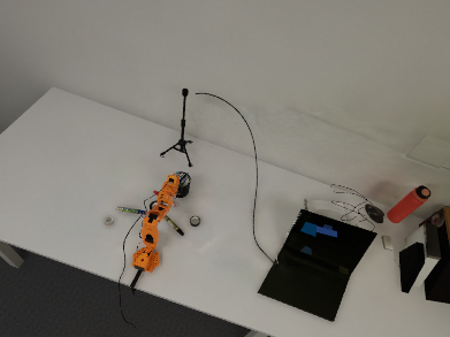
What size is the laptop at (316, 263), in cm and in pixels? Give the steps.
True span ≈ 40.3 cm
Edges: (295, 306), (338, 220)
Apparent span = sqrt((338 - 295)^2 + (306 - 220)^2) = 96 px
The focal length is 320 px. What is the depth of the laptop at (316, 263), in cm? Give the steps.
Distance = focal length * true span / apparent span = 320 * 40.3 / 96 = 134.3 cm
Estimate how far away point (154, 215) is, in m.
1.209
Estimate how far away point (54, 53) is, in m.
1.591
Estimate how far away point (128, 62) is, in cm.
151.1
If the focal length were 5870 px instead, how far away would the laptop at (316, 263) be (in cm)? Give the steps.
Distance = focal length * true span / apparent span = 5870 * 40.3 / 96 = 2464.2 cm
